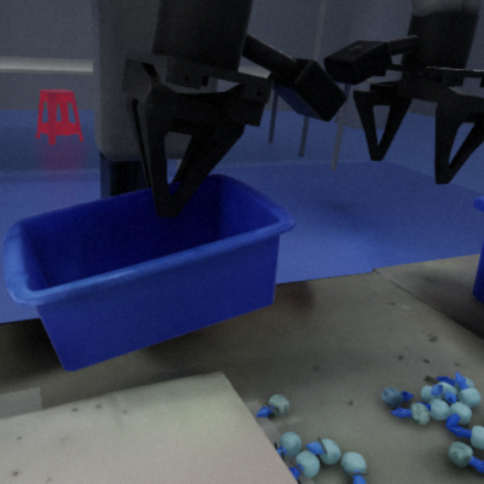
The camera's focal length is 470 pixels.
(1) Work out how long the blue plastic bin near (119, 284) is. Report lengths in mm.
Solution: about 149 millimetres
